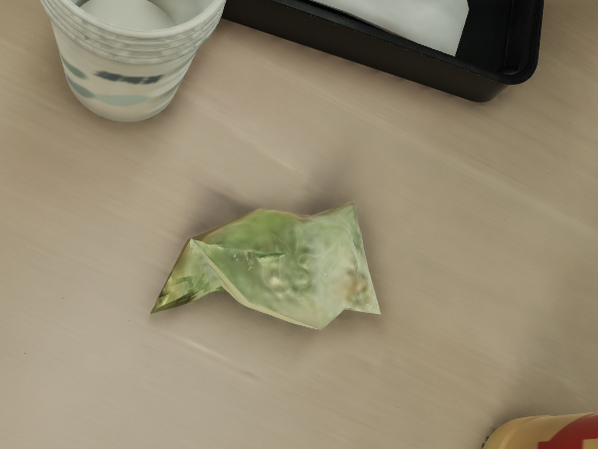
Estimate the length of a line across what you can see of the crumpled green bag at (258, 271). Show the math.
Actual span ≈ 9.1 cm
Edge pixels: (166, 280), (366, 262)
Apparent span = √((366 − 166)² + (280 − 262)²) = 201 px
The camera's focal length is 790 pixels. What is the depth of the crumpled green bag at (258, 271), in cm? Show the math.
Distance = focal length × actual span / apparent span = 790 × 9.1 / 201 = 35.8 cm
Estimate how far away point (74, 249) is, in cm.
36.1
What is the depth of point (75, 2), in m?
0.351
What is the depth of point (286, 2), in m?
0.379
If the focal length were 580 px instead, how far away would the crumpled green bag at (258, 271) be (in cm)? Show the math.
Distance = focal length × actual span / apparent span = 580 × 9.1 / 201 = 26.3 cm
